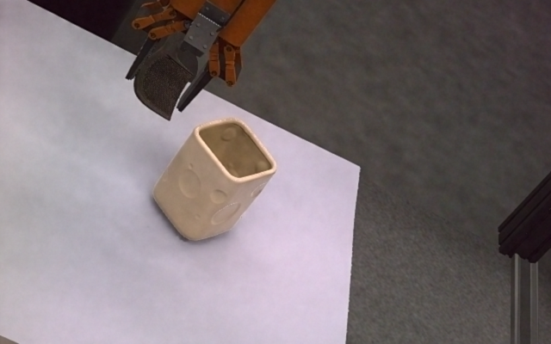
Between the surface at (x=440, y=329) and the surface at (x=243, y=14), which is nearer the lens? surface at (x=243, y=14)
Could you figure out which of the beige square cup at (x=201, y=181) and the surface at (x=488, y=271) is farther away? surface at (x=488, y=271)
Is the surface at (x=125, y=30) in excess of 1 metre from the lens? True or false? true
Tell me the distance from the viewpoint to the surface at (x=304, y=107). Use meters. 3.15
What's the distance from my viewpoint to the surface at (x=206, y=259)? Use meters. 1.71
